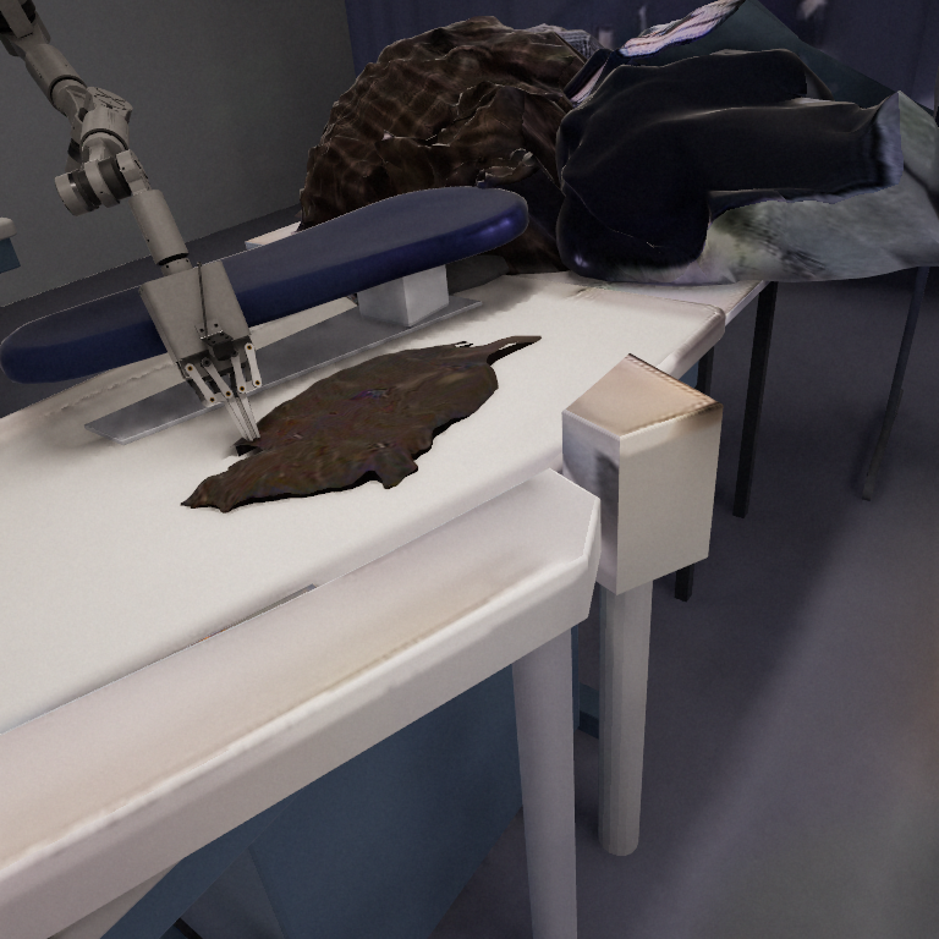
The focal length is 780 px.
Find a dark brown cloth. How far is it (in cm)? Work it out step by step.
Pixel: (422, 395)
Edge pixels: (187, 497), (497, 378)
Apparent size = √((497 - 187)² + (497 - 378)²) = 332 px
True size ≈ 42.5 cm
Distance from the camera = focal length · true size / apparent size = 780 · 42.5 / 332 = 99.8 cm
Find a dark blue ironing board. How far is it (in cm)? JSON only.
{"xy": [421, 226], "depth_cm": 120.2}
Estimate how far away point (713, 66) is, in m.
1.481
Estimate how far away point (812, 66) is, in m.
1.670
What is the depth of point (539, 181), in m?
1.382
